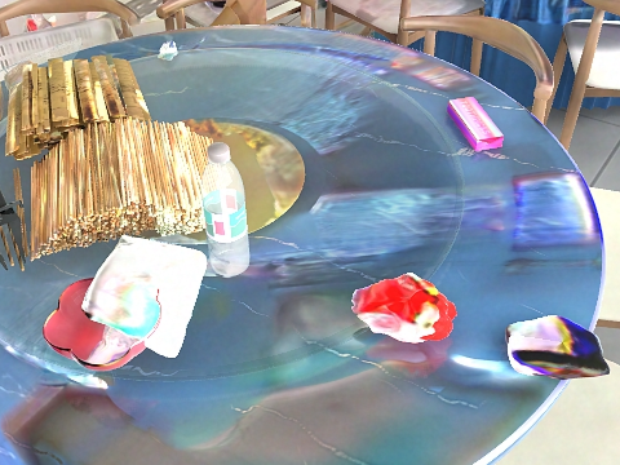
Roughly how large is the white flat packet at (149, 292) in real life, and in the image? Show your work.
True size: about 15.7 cm
Opposite edges: (95, 274), (193, 307)
Apparent size = sqrt((193 - 95)^2 + (307 - 274)^2) = 103 px
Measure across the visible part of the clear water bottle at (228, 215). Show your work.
True size: about 6.4 cm
Opposite edges: (204, 218), (245, 214)
Apparent size = sqrt((245 - 204)^2 + (218 - 214)^2) = 41 px
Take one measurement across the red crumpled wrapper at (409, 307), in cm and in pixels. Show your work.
True size: about 15.3 cm
Opposite edges: (355, 290), (452, 321)
Apparent size = sqrt((452 - 355)^2 + (321 - 290)^2) = 102 px
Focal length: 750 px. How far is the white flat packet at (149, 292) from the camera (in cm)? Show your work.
Depth = focal length * true size / apparent size = 750 * 15.7 / 103 = 114.3 cm
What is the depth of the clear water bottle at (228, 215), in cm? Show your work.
Depth = focal length * true size / apparent size = 750 * 6.4 / 41 = 117.1 cm
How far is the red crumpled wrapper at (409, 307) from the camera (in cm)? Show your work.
Depth = focal length * true size / apparent size = 750 * 15.3 / 102 = 112.5 cm
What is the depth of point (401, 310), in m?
1.117
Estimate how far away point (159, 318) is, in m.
1.105
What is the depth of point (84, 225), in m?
1.286
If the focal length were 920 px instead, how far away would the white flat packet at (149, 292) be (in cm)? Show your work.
Depth = focal length * true size / apparent size = 920 * 15.7 / 103 = 140.2 cm
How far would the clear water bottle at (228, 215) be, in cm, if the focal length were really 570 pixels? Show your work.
Depth = focal length * true size / apparent size = 570 * 6.4 / 41 = 89.0 cm
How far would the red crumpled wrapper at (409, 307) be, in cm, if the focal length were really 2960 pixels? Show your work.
Depth = focal length * true size / apparent size = 2960 * 15.3 / 102 = 444.0 cm
